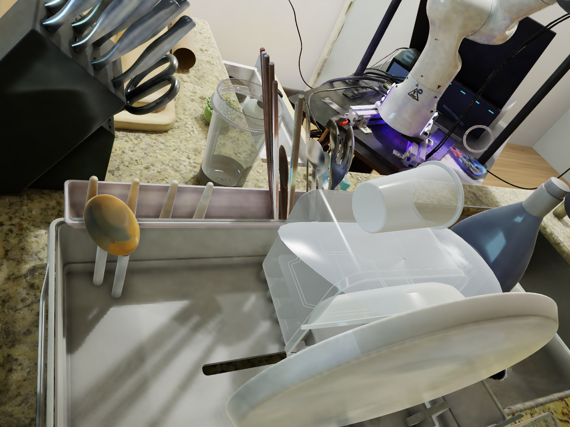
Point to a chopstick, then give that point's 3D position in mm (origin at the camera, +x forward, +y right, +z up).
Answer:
[276, 171], at (474, -10, 48)

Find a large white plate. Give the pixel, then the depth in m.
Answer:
(432,363), 0.282 m

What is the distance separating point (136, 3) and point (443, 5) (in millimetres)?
813

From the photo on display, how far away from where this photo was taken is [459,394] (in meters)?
0.493

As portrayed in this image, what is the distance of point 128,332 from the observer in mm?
435

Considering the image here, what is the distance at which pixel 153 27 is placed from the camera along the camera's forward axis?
43.1cm

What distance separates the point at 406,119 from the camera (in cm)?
119.0

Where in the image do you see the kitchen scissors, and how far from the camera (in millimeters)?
[131, 90], 520 millimeters

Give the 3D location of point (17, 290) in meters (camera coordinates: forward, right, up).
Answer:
(0.442, -0.281, -0.081)

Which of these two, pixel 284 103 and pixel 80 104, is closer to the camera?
pixel 80 104

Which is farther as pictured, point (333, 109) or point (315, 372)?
point (333, 109)

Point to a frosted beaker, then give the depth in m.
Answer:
(431,183), 0.418 m

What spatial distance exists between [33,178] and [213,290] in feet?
0.842

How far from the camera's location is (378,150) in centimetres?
120.0

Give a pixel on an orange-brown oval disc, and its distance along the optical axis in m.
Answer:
(109, 210), 0.412 m

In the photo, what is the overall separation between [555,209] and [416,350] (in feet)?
3.435

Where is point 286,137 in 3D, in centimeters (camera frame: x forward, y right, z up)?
(99.9, 0.4, 18.1)

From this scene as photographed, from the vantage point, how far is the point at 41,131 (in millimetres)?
467

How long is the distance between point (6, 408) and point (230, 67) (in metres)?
0.979

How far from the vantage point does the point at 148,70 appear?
0.537 metres

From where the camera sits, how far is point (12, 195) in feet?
1.704

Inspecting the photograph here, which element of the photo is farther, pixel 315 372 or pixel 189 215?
pixel 189 215
